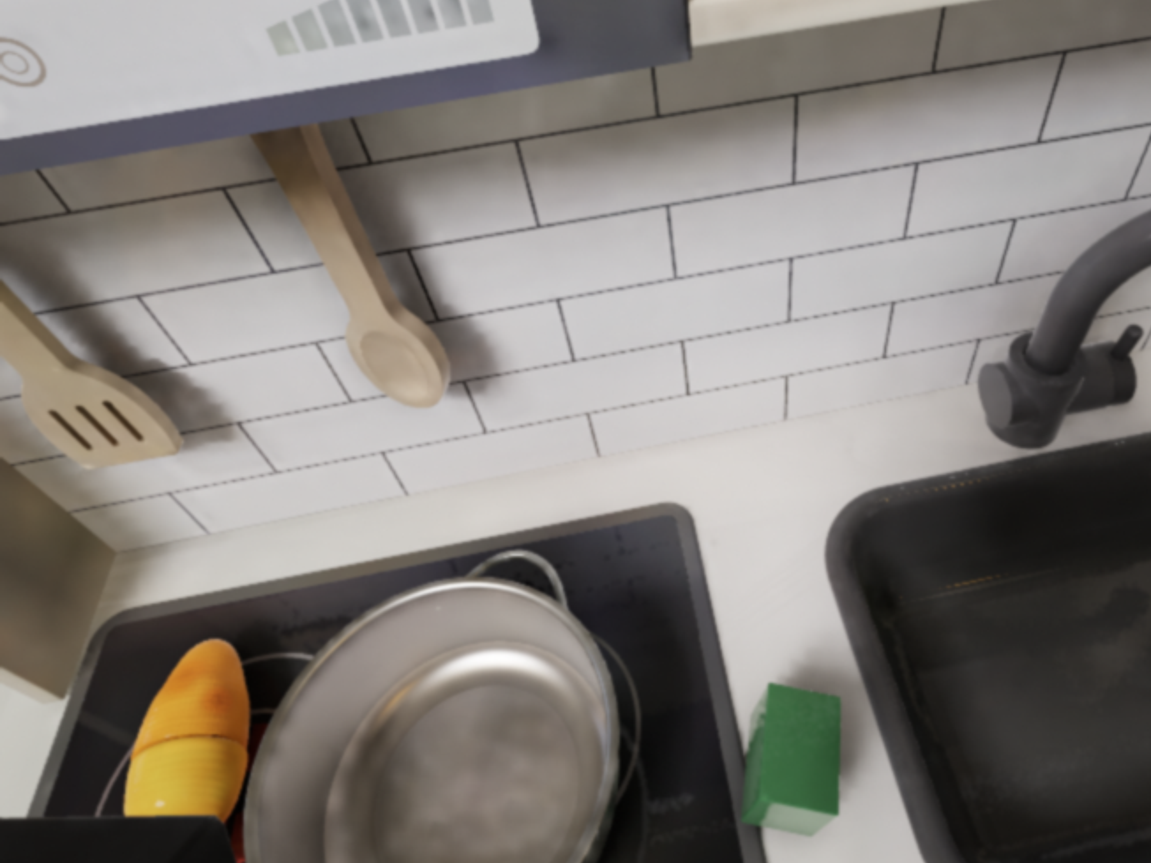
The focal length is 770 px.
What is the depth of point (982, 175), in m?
0.308
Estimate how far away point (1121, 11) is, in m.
0.266
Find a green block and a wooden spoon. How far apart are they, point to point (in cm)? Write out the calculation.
Green block: at (784, 795), depth ≈ 25.0 cm
Wooden spoon: at (410, 352), depth ≈ 28.8 cm
Difference across the image ≈ 19.7 cm
Depth difference = 28.8 − 25.0 = 3.8 cm
Straight-line distance = √(difference across the image² + depth difference²) = √(19.7² + 3.8²) = 20.1 cm
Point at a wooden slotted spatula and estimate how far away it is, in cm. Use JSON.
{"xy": [105, 420], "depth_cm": 29.0}
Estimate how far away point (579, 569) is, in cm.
35.0
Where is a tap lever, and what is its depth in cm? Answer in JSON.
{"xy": [1121, 387], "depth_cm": 35.7}
